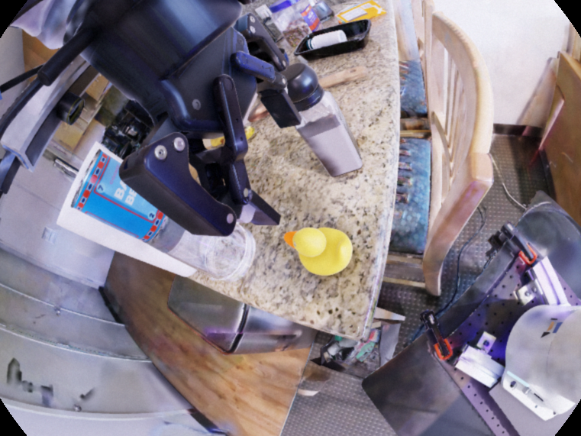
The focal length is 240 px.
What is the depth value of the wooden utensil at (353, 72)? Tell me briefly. Roughly 16.4 inches from the viewpoint.
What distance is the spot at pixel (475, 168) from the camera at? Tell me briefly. Estimated at 7.1 inches.
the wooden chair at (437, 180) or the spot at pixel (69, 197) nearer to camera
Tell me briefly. That would be the spot at pixel (69, 197).
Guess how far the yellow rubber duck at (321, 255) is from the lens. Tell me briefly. Roughly 11.1 inches.
